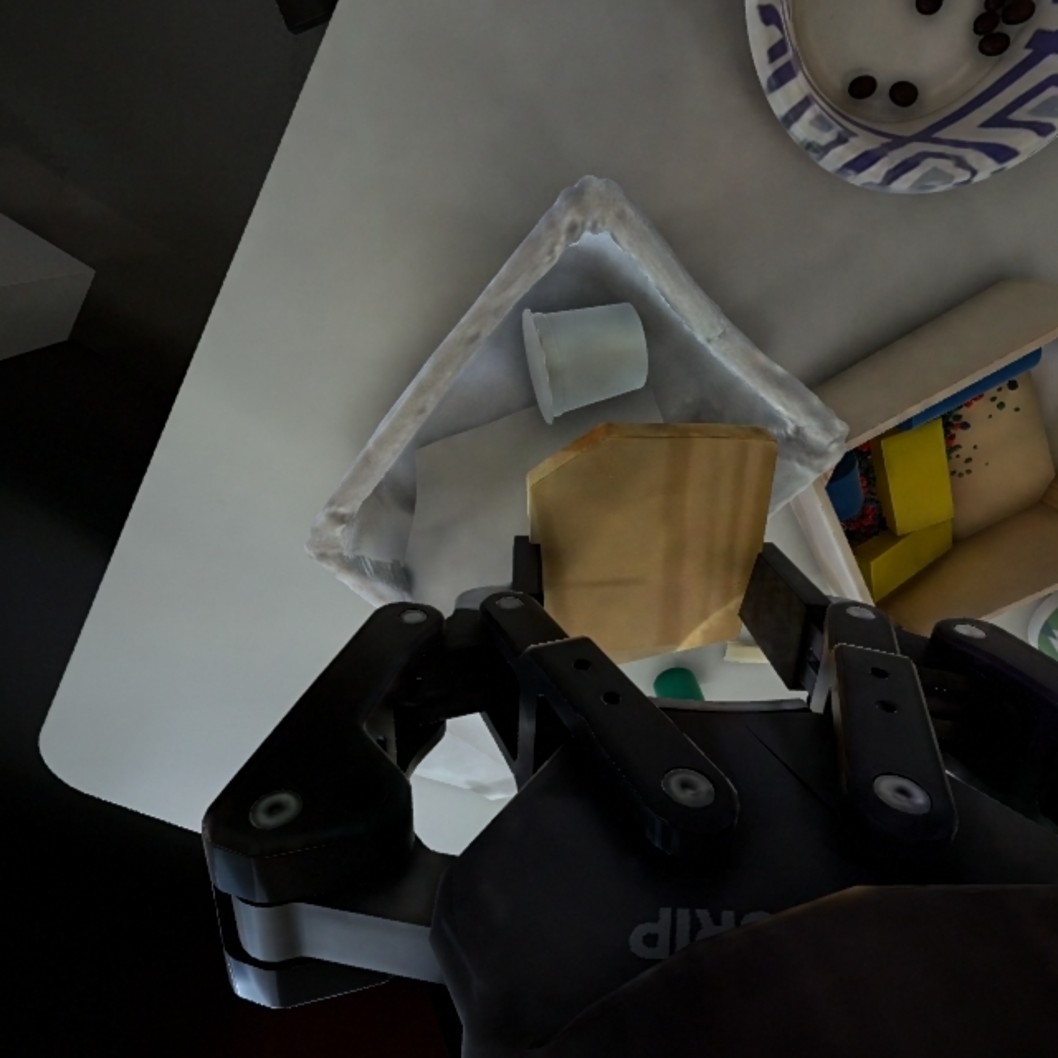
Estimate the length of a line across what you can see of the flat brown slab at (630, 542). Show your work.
True span: about 5.9 cm
Edge pixels: (529, 541), (763, 545)
Span in pixels = sqrt((763 - 529)^2 + (545 - 541)^2) = 234 px
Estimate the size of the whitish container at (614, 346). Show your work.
True span: about 5.5 cm
Edge pixels: (529, 368), (646, 345)
Span in pixels = sqrt((646 - 529)^2 + (368 - 345)^2) = 119 px
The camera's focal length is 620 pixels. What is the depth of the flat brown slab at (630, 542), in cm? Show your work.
Distance from the camera = focal length * true span / span in pixels = 620 * 5.9 / 234 = 15.6 cm
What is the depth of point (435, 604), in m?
0.27
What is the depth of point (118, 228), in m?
0.91
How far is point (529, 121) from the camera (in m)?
0.26
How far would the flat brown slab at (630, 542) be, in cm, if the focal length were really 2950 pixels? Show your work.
Distance from the camera = focal length * true span / span in pixels = 2950 * 5.9 / 234 = 74.4 cm
